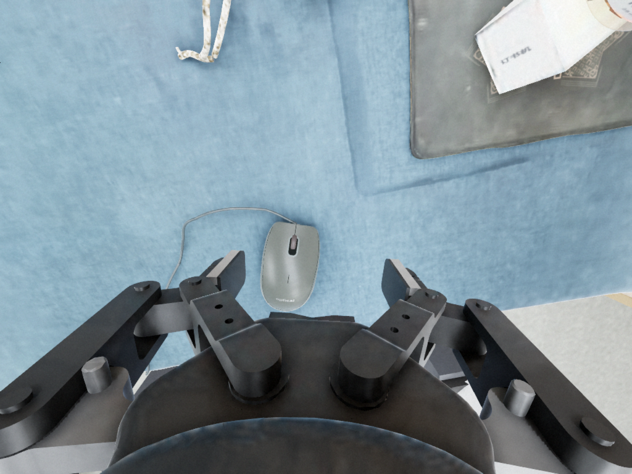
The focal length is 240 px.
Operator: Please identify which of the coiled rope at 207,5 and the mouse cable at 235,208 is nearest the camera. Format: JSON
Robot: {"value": "coiled rope"}
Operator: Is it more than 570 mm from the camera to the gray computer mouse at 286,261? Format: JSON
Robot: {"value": false}
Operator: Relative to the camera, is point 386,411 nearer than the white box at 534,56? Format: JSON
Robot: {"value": true}
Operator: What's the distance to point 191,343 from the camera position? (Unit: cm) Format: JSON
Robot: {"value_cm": 9.9}
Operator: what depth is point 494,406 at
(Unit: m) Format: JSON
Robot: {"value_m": 0.064}
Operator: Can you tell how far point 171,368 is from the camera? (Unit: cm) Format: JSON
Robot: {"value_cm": 45.9}
